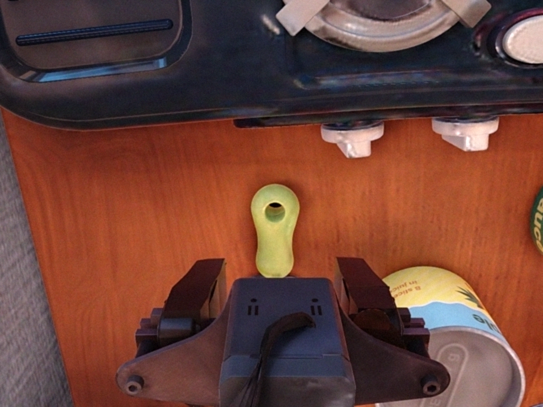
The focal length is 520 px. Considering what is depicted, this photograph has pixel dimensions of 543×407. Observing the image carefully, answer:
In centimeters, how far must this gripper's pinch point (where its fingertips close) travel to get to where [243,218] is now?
5.1

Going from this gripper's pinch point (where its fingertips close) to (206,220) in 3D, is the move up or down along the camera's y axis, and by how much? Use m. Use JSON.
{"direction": "up", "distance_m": 0.023}

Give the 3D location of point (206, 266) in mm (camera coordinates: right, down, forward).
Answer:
(-26, 25, 206)

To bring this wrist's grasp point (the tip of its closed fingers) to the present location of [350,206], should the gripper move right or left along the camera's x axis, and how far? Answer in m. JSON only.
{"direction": "right", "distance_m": 0.035}

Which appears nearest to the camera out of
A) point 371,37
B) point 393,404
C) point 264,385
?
point 264,385

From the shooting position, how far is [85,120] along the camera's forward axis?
20.1 centimetres

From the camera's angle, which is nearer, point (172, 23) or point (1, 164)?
point (172, 23)

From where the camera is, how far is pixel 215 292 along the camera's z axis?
0.622 ft

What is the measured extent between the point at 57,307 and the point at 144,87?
15.0 centimetres

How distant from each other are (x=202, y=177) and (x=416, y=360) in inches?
5.48

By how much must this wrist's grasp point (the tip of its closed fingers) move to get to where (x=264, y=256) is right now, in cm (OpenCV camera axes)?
(-0.7, -0.6, 2.9)

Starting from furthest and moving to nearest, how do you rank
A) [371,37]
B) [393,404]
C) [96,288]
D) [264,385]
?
[96,288] → [393,404] → [371,37] → [264,385]

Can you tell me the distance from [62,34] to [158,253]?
0.12 meters

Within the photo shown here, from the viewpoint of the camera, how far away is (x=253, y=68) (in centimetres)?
19.2

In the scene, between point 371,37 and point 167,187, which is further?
point 167,187

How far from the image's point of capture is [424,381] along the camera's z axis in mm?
156

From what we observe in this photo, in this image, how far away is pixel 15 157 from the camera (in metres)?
0.25

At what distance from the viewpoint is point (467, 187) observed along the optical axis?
253 mm

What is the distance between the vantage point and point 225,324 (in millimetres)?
152

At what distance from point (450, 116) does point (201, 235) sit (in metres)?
0.13

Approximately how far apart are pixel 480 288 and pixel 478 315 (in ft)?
0.15

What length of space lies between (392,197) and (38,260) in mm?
186

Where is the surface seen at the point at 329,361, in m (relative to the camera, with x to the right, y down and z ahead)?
(0.013, 0.035, 0.113)

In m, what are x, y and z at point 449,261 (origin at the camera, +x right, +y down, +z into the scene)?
(0.092, 0.030, 0.267)

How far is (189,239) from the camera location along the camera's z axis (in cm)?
26.6

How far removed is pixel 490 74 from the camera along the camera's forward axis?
0.19 metres
